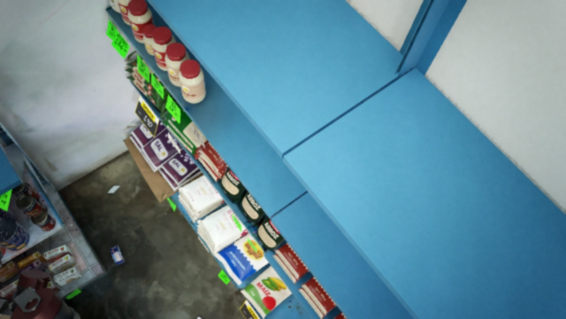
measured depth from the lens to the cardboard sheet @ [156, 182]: 2.29 m.
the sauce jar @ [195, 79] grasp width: 0.07 m.
